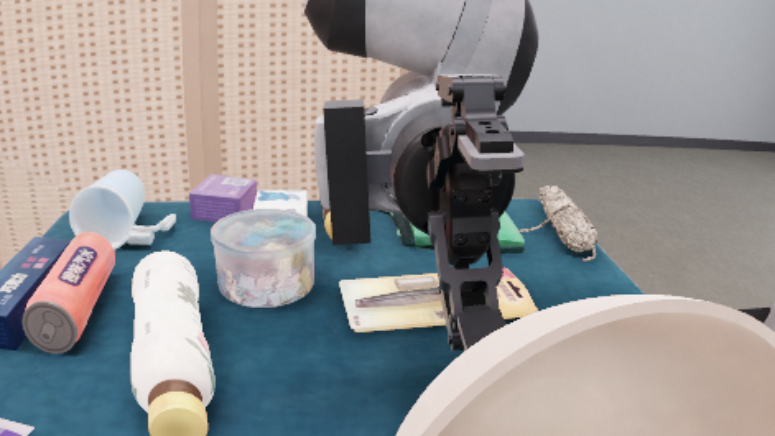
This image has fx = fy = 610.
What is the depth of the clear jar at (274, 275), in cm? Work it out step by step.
Actual size ≈ 9.8 cm
Edge pixels: (217, 278), (314, 273)
Apparent size = √((314 - 217)² + (278 - 273)²) = 97 px
Distance = focal length × actual size / apparent size = 610 × 9.8 / 97 = 61.6 cm
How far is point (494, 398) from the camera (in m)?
0.170
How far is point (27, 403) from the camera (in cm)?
40.6
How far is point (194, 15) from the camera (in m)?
1.056
